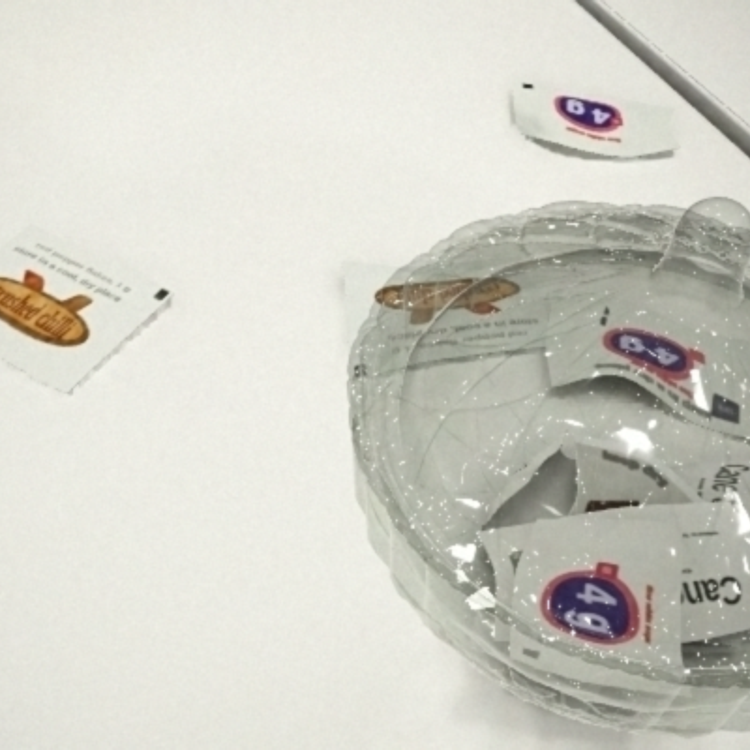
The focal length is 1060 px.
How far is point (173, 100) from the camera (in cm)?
39.4
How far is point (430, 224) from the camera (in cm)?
34.7
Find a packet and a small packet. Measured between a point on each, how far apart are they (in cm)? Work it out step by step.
Packet: at (44, 300), depth ≈ 32.2 cm
Small packet: at (604, 130), depth ≈ 37.3 cm
Difference in the image plane ≈ 19.5 cm
Depth difference = 37.3 - 32.2 = 5.1 cm
Total distance = √(difference in the image plane² + depth difference²) = √(19.5² + 5.1²) = 20.2 cm
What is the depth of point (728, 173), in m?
0.36
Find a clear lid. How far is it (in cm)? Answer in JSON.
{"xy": [602, 458], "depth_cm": 19.0}
